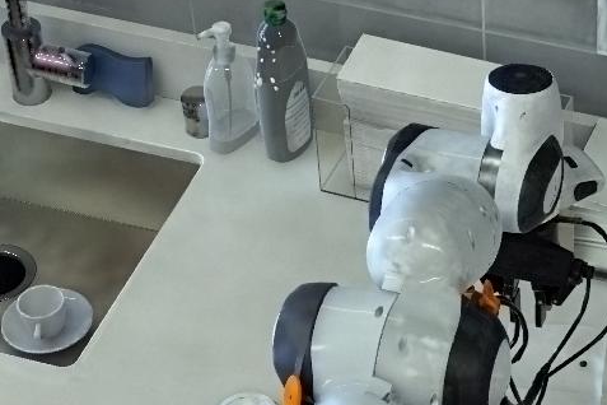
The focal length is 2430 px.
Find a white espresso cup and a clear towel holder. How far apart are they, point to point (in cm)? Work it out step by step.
White espresso cup: at (47, 301), depth ≈ 320.1 cm
Clear towel holder: at (326, 103), depth ≈ 300.9 cm
Offset across the image ≈ 44.8 cm
Depth offset = 320.1 - 300.9 = 19.2 cm
Total distance = √(offset across the image² + depth offset²) = √(44.8² + 19.2²) = 48.7 cm
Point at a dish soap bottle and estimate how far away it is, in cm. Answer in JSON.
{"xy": [284, 127], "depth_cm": 311.3}
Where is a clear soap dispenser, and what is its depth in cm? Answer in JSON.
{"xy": [227, 96], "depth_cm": 310.8}
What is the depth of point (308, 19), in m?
3.10
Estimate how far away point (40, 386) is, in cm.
289.5
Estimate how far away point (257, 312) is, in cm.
297.2
